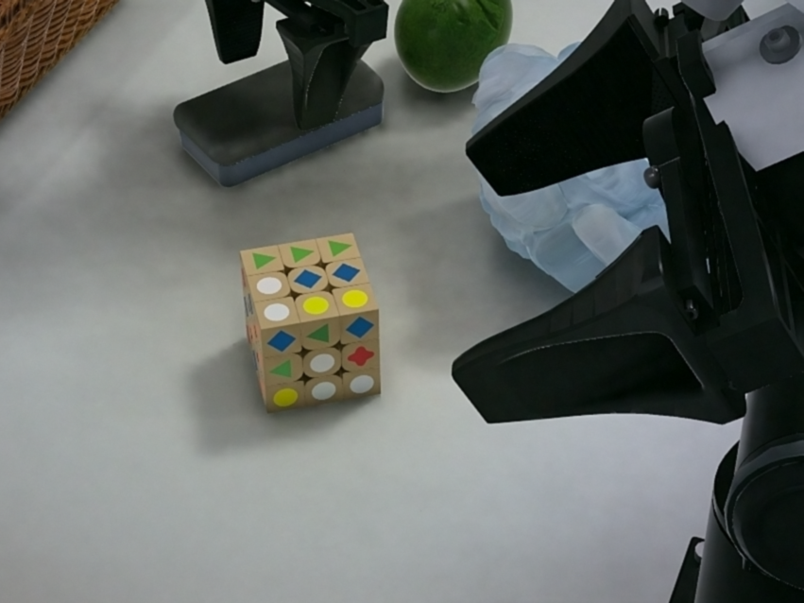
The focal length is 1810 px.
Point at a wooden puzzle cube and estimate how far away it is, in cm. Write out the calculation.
Pixel: (304, 283)
Opposite edges: (299, 241), (326, 403)
Size in the image = √((326 − 299)² + (403 − 241)²) = 164 px
Real size ≈ 7.8 cm
Distance from the camera = focal length × real size ÷ size in the image = 1810 × 7.8 ÷ 164 = 86.1 cm
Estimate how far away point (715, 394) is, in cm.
46.8
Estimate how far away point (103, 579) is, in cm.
78.7
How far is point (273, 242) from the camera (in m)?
0.950
